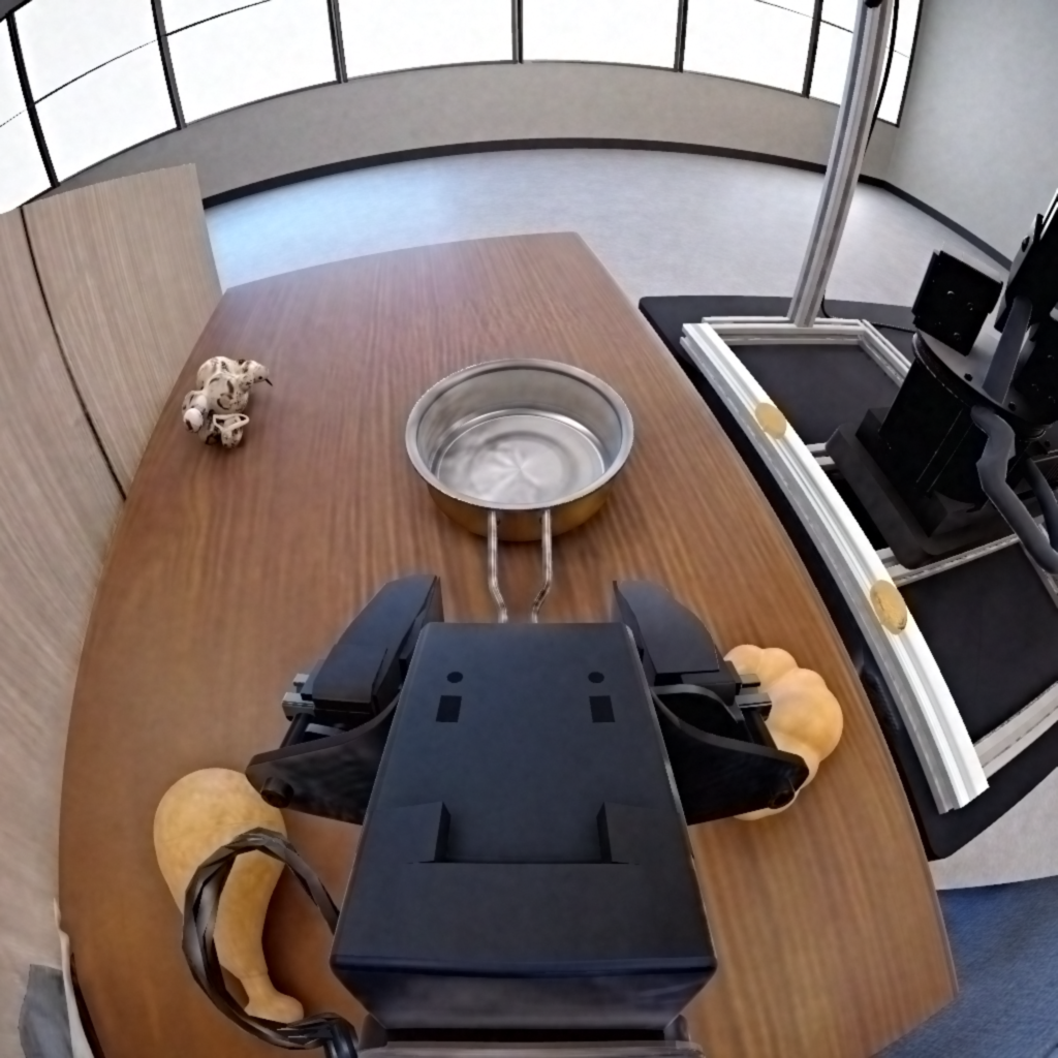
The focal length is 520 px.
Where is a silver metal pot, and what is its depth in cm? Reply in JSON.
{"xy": [553, 417], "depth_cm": 26.9}
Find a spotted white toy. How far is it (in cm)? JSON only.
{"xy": [224, 397], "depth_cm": 24.7}
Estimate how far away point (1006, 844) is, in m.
0.608
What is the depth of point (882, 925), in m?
0.117
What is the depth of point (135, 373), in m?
0.258
